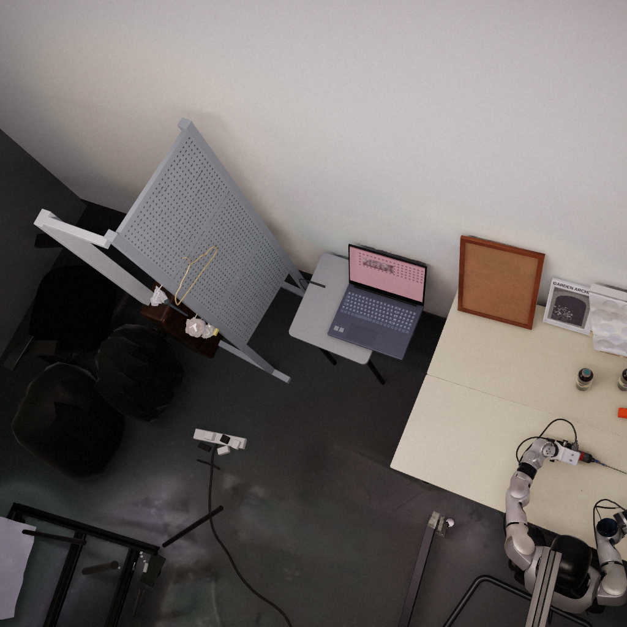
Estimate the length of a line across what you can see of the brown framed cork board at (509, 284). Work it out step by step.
Real span ≈ 29.7 cm
Edge pixels: (458, 274), (538, 291)
Apparent span = √((538 − 458)² + (291 − 274)²) = 82 px
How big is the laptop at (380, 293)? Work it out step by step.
Real span ≈ 41.8 cm
Edge pixels: (365, 348), (391, 256)
Apparent span = √((391 − 365)² + (348 − 256)²) = 96 px
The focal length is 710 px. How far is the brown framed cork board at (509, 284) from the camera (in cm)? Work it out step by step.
Depth = focal length × real span ÷ apparent span = 710 × 29.7 ÷ 82 = 257.2 cm
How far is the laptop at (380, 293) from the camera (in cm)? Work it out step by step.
Depth = focal length × real span ÷ apparent span = 710 × 41.8 ÷ 96 = 309.1 cm
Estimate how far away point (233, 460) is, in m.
3.70
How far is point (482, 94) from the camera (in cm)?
174.4
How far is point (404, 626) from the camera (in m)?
3.09
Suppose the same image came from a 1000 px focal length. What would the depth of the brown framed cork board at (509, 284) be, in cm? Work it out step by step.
Depth = focal length × real span ÷ apparent span = 1000 × 29.7 ÷ 82 = 362.2 cm
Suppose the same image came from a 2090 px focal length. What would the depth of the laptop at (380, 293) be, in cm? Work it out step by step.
Depth = focal length × real span ÷ apparent span = 2090 × 41.8 ÷ 96 = 910.0 cm
